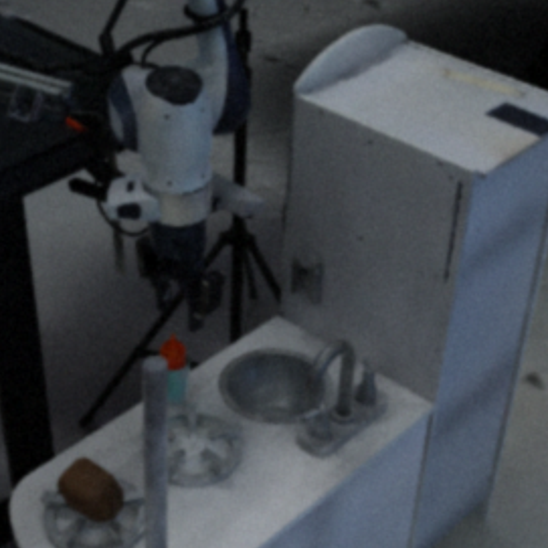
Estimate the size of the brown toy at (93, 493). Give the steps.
True size ≈ 8.6 cm
Edges: (67, 467), (117, 517)
Apparent size = sqrt((117 - 67)^2 + (517 - 467)^2) = 71 px
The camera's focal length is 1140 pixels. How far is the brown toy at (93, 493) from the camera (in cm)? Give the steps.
Depth = focal length * true size / apparent size = 1140 * 8.6 / 71 = 138.1 cm
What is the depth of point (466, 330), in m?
1.625
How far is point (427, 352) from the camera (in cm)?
159.3
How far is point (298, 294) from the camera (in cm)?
173.3
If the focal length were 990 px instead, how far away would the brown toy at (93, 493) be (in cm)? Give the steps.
Depth = focal length * true size / apparent size = 990 * 8.6 / 71 = 119.9 cm
